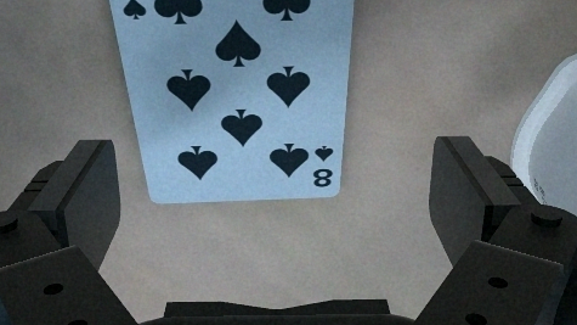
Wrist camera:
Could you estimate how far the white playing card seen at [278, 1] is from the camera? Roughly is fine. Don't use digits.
fifteen centimetres
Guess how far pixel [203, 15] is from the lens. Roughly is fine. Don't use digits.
fifteen centimetres
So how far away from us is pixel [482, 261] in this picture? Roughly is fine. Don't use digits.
nine centimetres
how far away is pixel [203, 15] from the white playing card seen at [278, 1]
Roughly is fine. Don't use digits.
two centimetres
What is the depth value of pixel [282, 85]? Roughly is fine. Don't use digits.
seventeen centimetres
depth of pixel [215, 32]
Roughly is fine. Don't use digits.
sixteen centimetres
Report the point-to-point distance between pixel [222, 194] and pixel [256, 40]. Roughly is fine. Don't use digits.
six centimetres
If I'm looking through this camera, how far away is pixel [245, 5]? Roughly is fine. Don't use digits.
fifteen centimetres
